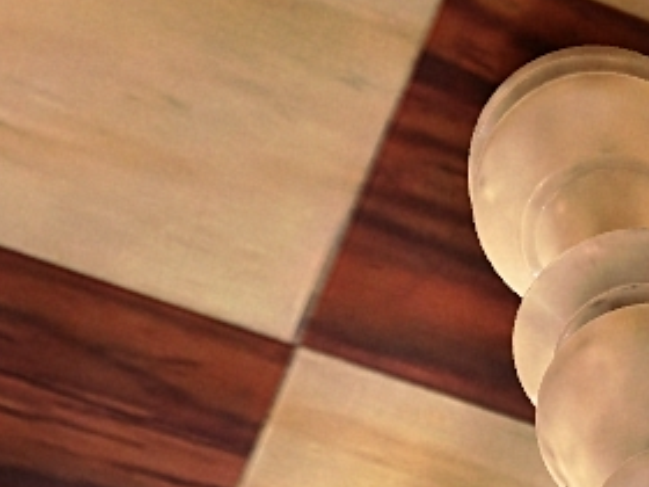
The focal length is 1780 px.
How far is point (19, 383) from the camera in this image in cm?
12.6

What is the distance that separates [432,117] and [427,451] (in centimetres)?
2.6

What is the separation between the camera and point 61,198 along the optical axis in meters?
0.12

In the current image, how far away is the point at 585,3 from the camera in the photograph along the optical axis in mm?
113

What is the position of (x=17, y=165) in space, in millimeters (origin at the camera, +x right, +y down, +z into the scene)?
(-20, -5, 119)

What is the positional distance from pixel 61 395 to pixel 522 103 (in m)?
0.04

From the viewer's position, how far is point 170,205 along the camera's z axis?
0.395 ft

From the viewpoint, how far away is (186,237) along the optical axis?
4.78 inches

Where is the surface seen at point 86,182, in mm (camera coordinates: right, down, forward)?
(-16, -4, 120)

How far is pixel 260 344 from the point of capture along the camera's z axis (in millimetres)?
125

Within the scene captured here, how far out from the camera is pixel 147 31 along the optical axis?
0.378 feet

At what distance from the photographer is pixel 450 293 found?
12.2 centimetres

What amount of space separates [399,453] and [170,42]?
0.03m
